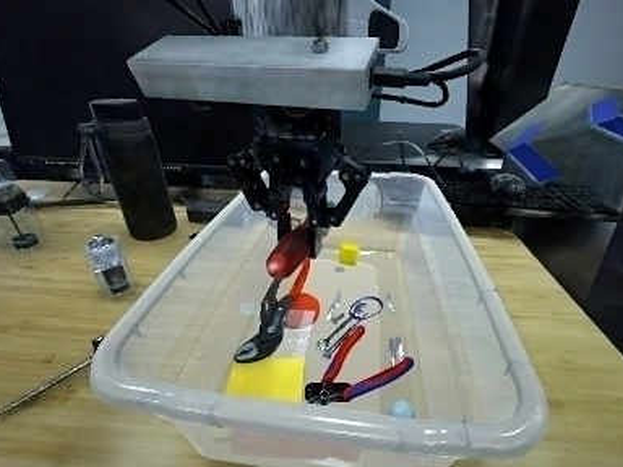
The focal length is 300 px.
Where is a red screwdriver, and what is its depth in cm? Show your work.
Position in the image: (296, 253)
Edges: (282, 239), (306, 259)
Span in pixels = sqrt((306 - 282)^2 + (259 - 239)^2) = 31 px
Physical span: about 3.0 cm
Depth = focal length * physical span / span in pixels = 300 * 3.0 / 31 = 29.0 cm
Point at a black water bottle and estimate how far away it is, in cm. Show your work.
Position in the image: (145, 198)
Edges: (107, 123), (139, 241)
Span in pixels = sqrt((139 - 107)^2 + (241 - 123)^2) = 122 px
Physical span: about 20.2 cm
Depth = focal length * physical span / span in pixels = 300 * 20.2 / 122 = 49.7 cm
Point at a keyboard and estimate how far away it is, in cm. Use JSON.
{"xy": [558, 208], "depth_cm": 56.4}
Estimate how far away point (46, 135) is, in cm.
65.9
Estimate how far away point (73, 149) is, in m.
0.664
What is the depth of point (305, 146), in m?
0.255
